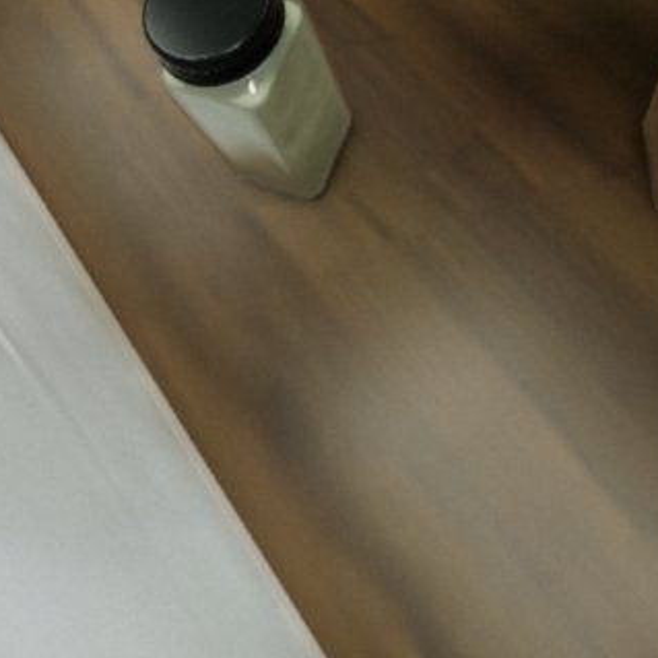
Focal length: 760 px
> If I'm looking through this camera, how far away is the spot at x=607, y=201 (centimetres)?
27.4 centimeters.
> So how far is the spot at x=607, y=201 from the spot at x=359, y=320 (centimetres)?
About 9.6 centimeters, straight-line.
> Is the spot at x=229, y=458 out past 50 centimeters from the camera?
No
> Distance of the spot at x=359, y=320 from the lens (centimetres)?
The depth is 28.4 centimeters.
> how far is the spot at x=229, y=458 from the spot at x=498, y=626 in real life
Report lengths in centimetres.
Around 10.2 centimeters, point to point.
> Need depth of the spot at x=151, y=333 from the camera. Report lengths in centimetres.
30.0 centimeters from the camera.
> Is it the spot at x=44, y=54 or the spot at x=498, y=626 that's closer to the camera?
The spot at x=498, y=626, I think.
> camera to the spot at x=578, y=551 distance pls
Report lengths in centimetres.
It's roughly 25.7 centimeters from the lens.
